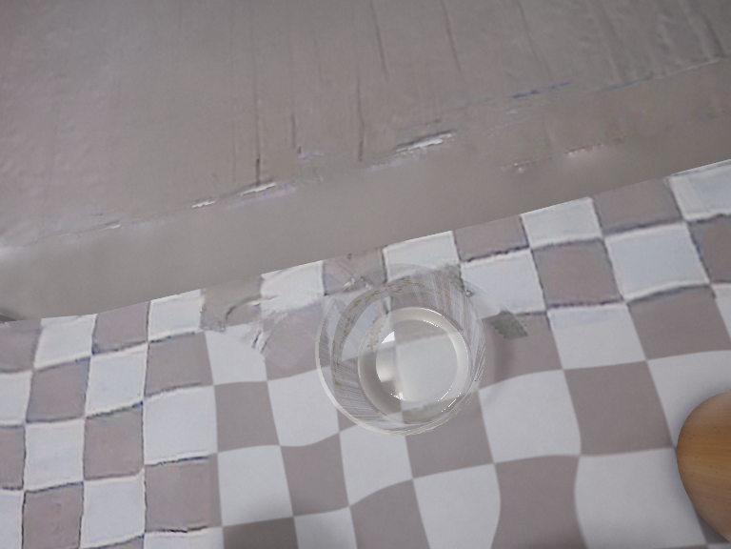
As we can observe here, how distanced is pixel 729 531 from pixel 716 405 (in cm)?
4.9

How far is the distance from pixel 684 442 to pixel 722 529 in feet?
0.114

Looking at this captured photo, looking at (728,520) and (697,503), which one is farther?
(697,503)

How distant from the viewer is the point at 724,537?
0.646 ft

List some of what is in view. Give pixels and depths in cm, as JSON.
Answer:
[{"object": "clear ribbed cup", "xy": [422, 344], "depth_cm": 24.2}]

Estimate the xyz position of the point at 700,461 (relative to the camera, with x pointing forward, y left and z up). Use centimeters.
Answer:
(19.0, -14.1, -7.9)

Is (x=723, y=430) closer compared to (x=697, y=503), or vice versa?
(x=723, y=430)

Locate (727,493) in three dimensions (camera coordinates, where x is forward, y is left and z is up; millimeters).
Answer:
(171, -137, -83)

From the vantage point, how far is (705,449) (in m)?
0.186

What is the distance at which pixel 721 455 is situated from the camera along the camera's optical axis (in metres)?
0.174

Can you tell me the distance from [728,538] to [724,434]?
5.8cm

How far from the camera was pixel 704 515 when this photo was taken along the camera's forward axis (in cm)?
19.8

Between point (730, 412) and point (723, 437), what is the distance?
12 millimetres

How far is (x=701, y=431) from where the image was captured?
0.194 metres

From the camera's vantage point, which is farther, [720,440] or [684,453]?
[684,453]

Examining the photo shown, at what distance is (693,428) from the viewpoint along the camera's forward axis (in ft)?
0.666

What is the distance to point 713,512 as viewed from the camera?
0.617 ft

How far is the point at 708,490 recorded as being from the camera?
18.5 cm
